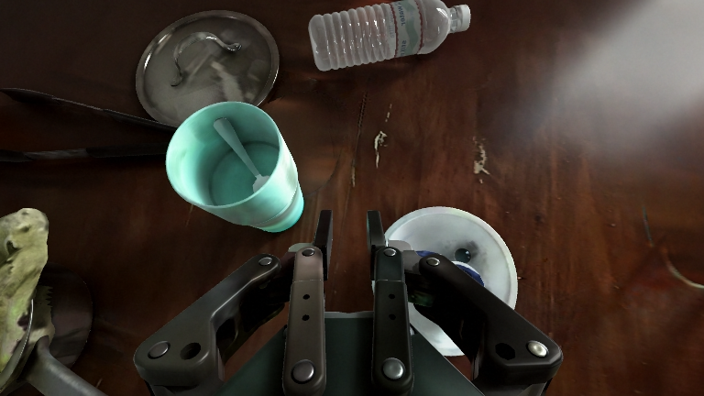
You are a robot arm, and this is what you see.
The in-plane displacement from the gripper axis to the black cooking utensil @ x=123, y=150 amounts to 27.0 centimeters to the left and 2.4 centimeters down.
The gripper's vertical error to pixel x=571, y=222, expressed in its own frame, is 8.3 centimeters down.
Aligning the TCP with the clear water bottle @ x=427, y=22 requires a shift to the right.
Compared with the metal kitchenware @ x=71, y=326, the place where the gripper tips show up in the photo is higher.
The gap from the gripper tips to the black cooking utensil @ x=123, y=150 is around 33.6 centimeters.
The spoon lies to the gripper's left.
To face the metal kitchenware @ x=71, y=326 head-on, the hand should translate 26.9 centimeters to the left and 15.0 centimeters down.
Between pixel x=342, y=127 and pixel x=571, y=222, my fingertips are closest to pixel x=342, y=127.
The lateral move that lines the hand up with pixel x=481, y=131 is 15.8 centimeters to the right.
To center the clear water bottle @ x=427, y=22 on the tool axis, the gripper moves 8.9 centimeters to the right and 11.0 centimeters up.
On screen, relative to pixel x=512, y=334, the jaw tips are higher.
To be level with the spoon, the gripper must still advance 9.9 centimeters.
